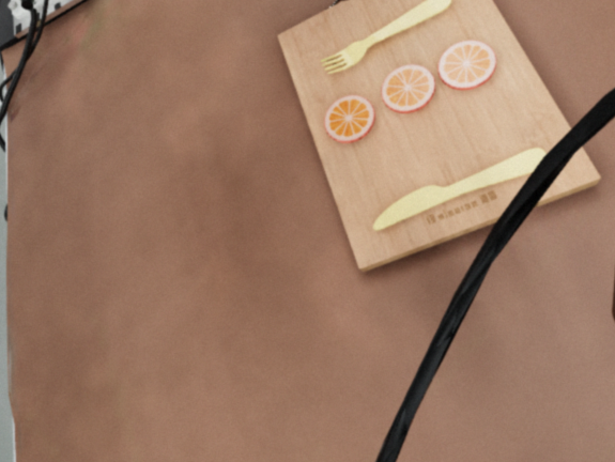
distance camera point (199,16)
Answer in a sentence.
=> The camera is separated from point (199,16) by 67.6 cm.
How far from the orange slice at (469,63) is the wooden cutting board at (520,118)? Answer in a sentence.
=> The real-world distance between the wooden cutting board at (520,118) and the orange slice at (469,63) is approximately 8.1 cm.
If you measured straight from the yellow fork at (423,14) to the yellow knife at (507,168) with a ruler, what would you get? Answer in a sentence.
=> The 3D distance between the yellow fork at (423,14) and the yellow knife at (507,168) comes to 20.8 cm.
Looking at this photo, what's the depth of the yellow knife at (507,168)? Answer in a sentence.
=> Relative to the camera, the yellow knife at (507,168) sits at a depth of 45.5 cm.
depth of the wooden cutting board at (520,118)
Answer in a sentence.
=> The photo places the wooden cutting board at (520,118) at a depth of 46.8 cm.
